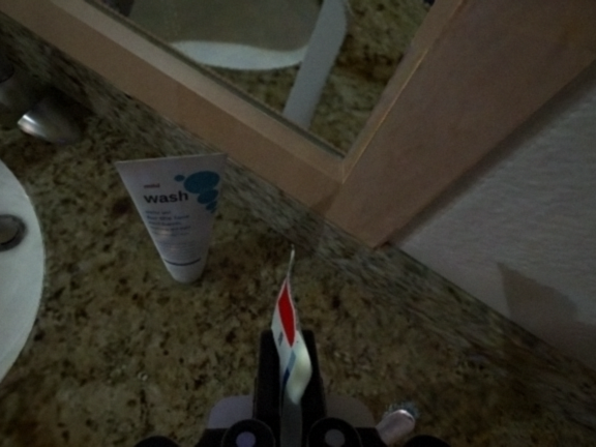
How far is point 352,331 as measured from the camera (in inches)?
14.84

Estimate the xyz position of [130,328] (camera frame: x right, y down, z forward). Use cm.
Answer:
(-15.7, 9.8, 32.8)

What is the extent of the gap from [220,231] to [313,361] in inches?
11.82

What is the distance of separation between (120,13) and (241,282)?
0.871ft

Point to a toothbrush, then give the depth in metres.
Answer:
[392,429], 0.182 metres

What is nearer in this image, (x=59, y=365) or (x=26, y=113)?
(x=59, y=365)

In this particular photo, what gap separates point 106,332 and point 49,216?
13.7cm

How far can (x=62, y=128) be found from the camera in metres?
0.385

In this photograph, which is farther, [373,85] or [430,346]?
[430,346]

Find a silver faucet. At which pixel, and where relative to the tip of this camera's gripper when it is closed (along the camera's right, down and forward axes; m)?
(27,111), offset (-0.293, -0.168, 0.251)

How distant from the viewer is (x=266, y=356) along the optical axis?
0.108 m

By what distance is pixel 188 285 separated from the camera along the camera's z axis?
358 mm

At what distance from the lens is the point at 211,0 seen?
0.238m

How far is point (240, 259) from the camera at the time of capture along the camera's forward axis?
382mm

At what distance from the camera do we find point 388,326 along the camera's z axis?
0.389 metres

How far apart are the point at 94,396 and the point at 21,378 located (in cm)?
6.3

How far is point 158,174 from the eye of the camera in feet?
0.668

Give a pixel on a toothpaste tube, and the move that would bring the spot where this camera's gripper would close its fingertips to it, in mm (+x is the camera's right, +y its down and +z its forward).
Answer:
[287,319], offset (1, -17, -21)

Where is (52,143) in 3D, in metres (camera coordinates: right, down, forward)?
(-0.278, -0.090, 0.389)

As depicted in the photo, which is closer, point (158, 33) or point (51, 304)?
point (158, 33)

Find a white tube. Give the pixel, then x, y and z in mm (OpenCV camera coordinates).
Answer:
[181,190], at (-74, -20, 222)
